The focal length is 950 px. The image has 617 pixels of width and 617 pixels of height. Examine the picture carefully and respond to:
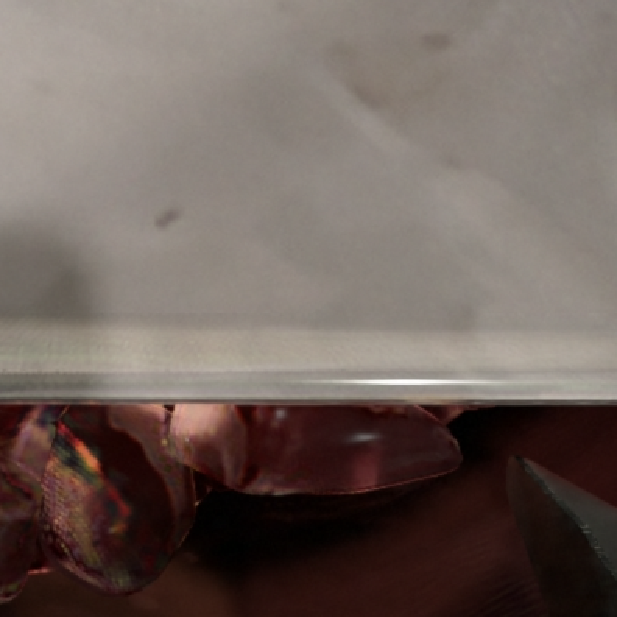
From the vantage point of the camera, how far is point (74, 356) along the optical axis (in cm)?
14.2

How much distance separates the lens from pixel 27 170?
0.147 meters

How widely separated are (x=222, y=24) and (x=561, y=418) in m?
0.135

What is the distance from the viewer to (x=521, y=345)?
147 millimetres

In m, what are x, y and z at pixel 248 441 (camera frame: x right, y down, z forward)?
(-0.013, 0.028, 0.202)

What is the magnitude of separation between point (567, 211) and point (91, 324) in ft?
0.250

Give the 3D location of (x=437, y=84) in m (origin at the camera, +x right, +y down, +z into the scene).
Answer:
(0.020, -0.036, 0.153)

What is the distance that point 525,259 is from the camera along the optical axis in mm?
150

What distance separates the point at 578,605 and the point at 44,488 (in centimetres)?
12.8

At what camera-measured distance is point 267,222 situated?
14.8 cm

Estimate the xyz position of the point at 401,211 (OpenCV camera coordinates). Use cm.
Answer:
(1.4, -1.5, 15.0)

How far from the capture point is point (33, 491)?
0.694 ft

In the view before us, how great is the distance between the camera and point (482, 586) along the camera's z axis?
18.1 cm

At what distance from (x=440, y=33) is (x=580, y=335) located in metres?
0.053

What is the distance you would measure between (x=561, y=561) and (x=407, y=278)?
46 millimetres

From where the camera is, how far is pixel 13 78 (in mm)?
149

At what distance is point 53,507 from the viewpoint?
8.24 inches

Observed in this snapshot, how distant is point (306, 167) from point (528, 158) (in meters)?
0.035
